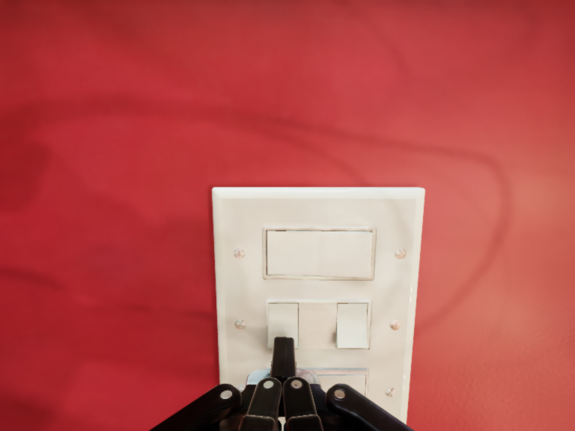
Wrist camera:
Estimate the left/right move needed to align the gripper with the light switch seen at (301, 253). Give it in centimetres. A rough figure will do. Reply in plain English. From here, 1 centimetre to the right.
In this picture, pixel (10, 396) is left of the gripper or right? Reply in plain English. Left, I think.
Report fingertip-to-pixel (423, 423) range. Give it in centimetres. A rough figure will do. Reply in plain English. 12 centimetres in a straight line.
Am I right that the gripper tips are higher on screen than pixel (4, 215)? No.
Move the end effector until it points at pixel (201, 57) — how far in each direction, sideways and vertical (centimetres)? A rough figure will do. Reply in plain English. The move is 5 centimetres to the left and 17 centimetres up.
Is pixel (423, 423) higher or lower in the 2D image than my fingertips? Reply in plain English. Pixel (423, 423) is lower in the 2D image.
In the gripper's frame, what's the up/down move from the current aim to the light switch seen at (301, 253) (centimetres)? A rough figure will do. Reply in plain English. Roughly 6 centimetres up.
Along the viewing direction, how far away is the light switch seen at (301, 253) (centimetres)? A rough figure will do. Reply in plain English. It's about 18 centimetres away.
